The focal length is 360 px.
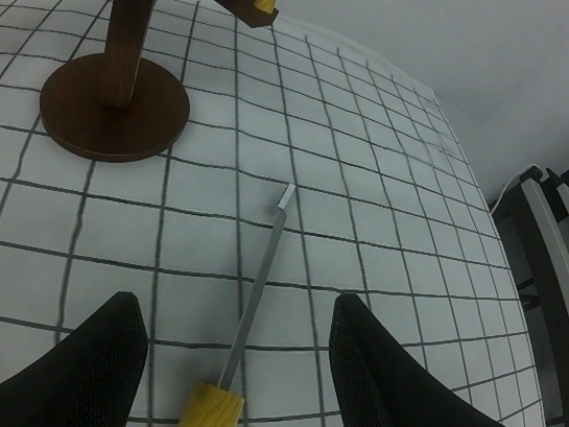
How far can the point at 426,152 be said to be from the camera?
39.9 centimetres

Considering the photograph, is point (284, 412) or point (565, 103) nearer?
point (284, 412)

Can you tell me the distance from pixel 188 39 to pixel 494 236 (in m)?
0.405

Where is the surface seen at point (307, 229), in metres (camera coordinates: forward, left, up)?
(0.246, -0.016, -0.011)

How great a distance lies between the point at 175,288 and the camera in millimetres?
180

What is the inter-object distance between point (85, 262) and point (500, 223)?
43.11 inches

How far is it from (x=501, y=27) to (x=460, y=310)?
0.434m

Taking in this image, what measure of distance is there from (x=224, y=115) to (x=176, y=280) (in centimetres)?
14.1

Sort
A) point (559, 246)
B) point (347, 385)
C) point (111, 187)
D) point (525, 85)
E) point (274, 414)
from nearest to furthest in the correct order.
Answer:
point (347, 385)
point (274, 414)
point (111, 187)
point (525, 85)
point (559, 246)

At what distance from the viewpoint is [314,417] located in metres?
0.176

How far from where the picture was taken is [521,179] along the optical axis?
2.409 ft

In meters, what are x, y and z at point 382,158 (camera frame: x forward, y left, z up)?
(0.342, -0.098, 0.055)

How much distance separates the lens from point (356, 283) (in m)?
0.241

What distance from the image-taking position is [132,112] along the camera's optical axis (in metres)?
0.219

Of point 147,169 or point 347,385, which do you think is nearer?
point 347,385

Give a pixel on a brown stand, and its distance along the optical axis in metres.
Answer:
(109, 90), 0.202 metres

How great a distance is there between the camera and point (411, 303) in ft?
0.841

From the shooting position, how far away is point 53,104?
19.2cm
